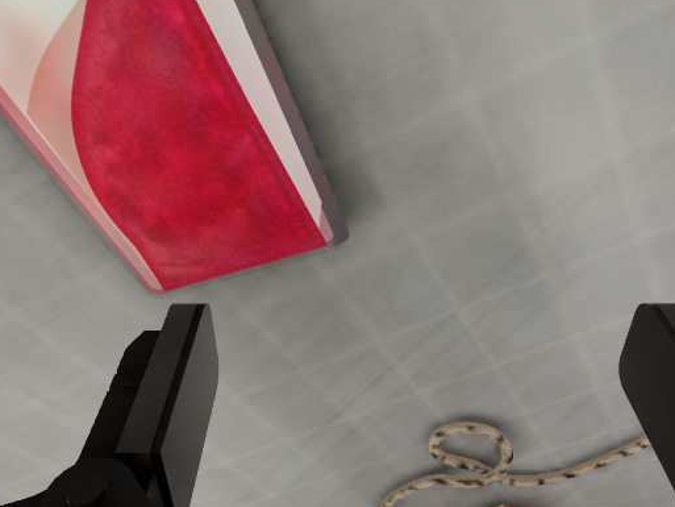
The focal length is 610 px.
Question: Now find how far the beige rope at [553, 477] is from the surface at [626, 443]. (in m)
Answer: 0.047 meters

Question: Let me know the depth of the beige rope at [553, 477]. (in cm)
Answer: 36.8 centimeters

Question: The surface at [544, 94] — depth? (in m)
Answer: 0.196 meters

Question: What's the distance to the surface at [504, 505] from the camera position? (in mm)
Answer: 400 millimeters

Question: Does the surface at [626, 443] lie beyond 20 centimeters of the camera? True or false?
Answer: True

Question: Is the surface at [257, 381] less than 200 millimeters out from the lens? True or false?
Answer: False

